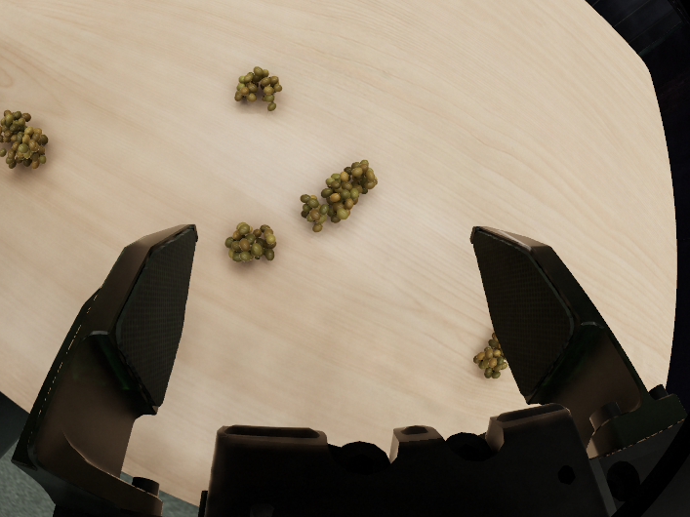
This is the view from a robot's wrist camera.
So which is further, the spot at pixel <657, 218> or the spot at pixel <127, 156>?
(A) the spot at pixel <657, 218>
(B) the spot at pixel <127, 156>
A

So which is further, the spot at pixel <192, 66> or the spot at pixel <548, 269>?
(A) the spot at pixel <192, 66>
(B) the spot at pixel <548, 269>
A

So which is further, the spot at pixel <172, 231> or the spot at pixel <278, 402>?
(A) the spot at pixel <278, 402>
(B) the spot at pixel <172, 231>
A

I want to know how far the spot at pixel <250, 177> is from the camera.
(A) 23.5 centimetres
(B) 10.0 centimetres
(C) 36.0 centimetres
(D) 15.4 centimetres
D

